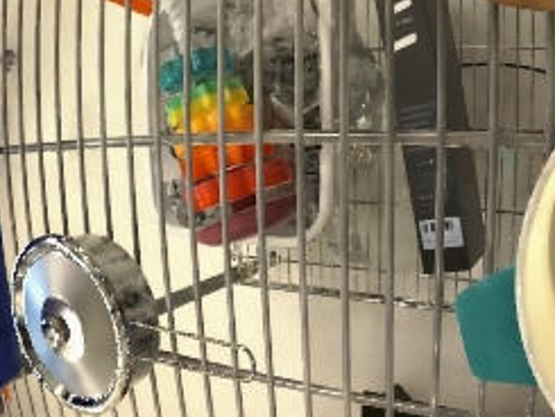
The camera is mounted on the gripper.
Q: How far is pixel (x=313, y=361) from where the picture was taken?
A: approximately 110.6 cm
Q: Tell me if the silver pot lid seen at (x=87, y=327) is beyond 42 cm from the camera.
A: no
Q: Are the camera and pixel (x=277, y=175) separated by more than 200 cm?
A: no
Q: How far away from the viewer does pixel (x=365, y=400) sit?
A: approximately 24.3 cm
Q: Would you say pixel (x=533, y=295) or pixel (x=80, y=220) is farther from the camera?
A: pixel (x=80, y=220)
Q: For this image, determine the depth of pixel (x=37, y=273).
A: approximately 30.1 cm
